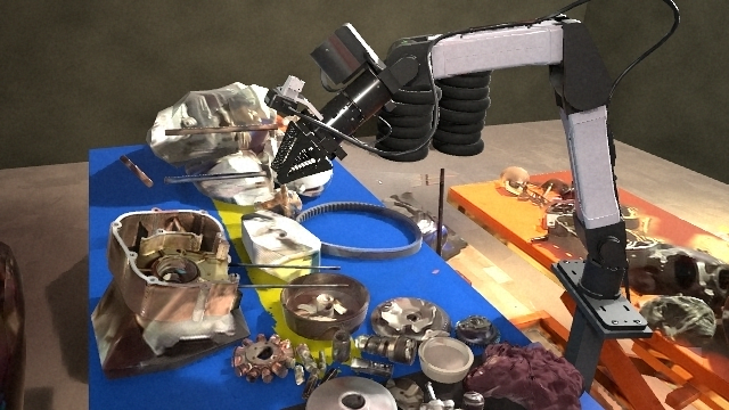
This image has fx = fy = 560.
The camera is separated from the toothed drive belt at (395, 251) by 1055 mm.
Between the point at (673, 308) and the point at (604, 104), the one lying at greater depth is the point at (673, 308).
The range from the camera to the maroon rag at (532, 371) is 729 mm.
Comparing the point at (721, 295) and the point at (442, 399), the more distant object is the point at (721, 295).
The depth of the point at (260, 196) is 1212 mm.
